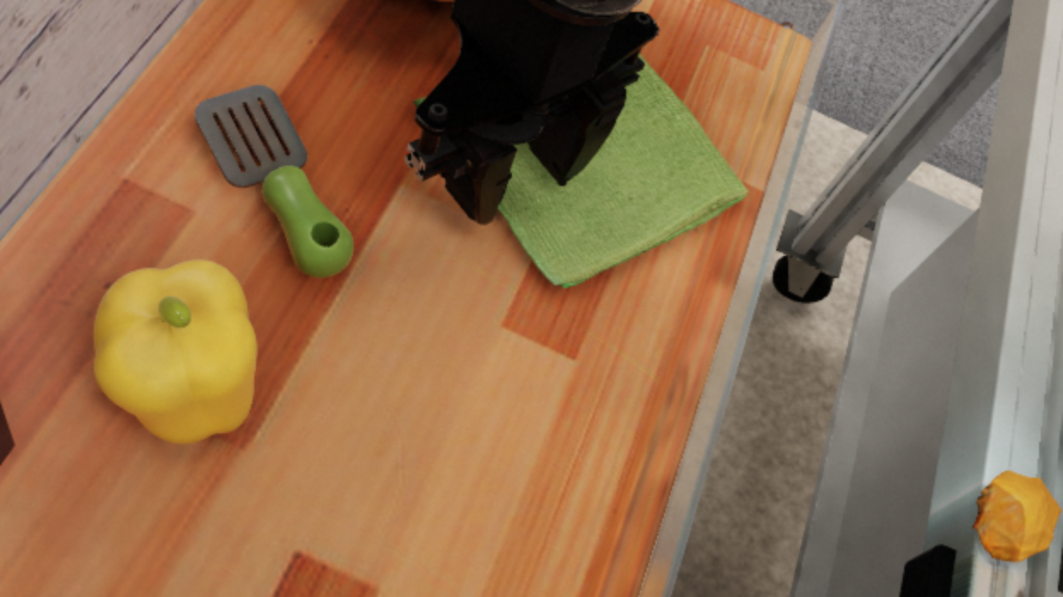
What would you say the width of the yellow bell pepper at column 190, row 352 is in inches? Around 1.8 inches
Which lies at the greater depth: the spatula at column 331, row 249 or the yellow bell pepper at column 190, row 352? The spatula
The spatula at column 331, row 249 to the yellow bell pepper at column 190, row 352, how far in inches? Around 3.2 inches
